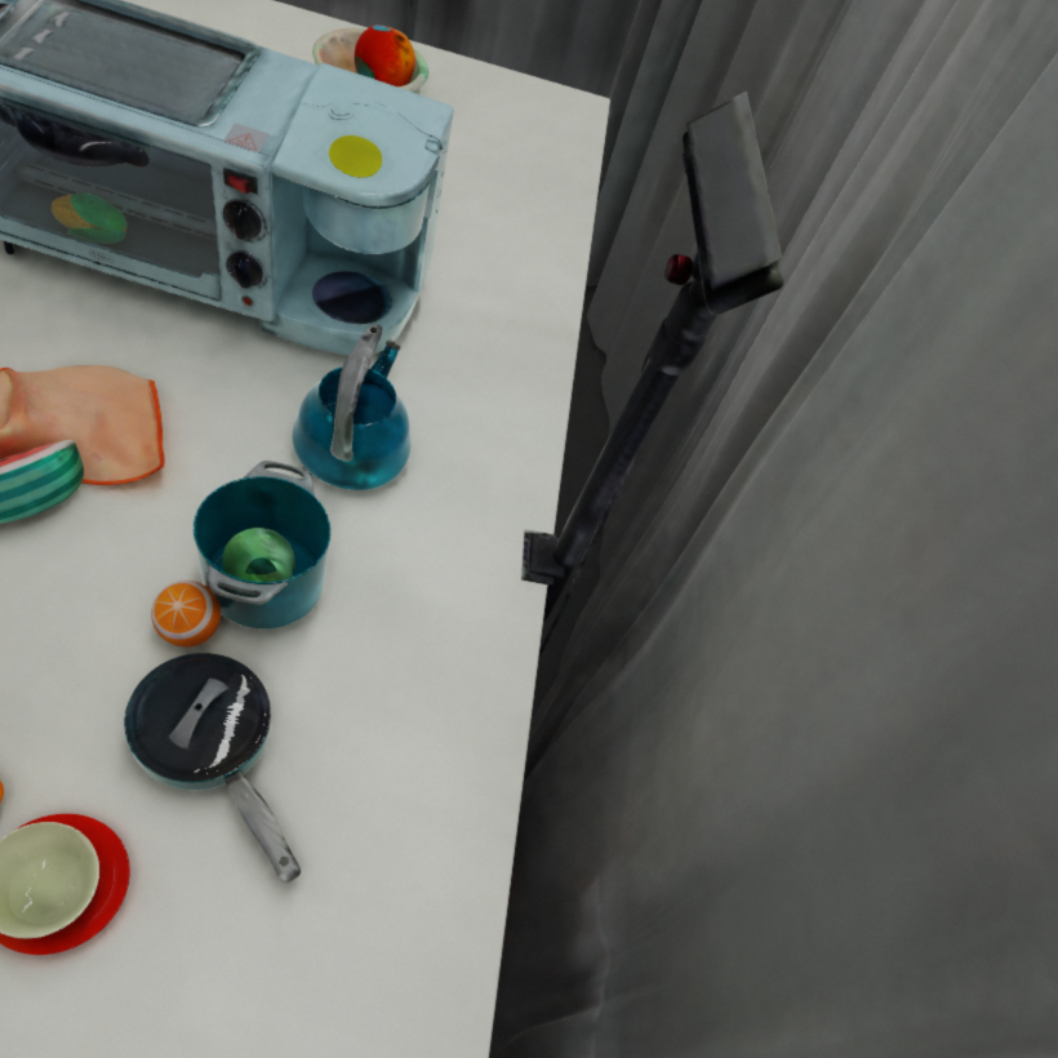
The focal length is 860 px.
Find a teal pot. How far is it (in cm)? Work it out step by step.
Pixel: (267, 492)
Edge pixels: (250, 471), (280, 626)
Apparent span = √((280 - 250)² + (626 - 471)²) = 158 px
Real span ≈ 13.9 cm
Depth = focal length · real span / apparent span = 860 · 13.9 / 158 = 75.7 cm
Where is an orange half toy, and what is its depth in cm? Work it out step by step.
Pixel: (183, 626)
Edge pixels: (151, 613), (220, 613)
Apparent span = 220 - 151 = 69 px
Real span ≈ 5.7 cm
Depth = focal length · real span / apparent span = 860 · 5.7 / 69 = 71.0 cm
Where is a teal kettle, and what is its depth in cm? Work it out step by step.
Pixel: (361, 408)
Edge pixels: (323, 378), (408, 459)
Apparent span = √((408 - 323)² + (459 - 378)²) = 117 px
Real span ≈ 11.5 cm
Depth = focal length · real span / apparent span = 860 · 11.5 / 117 = 84.5 cm
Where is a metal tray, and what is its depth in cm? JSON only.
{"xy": [94, 61], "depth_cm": 81.1}
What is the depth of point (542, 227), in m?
1.145
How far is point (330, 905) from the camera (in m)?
0.677
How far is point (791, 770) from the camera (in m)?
0.475
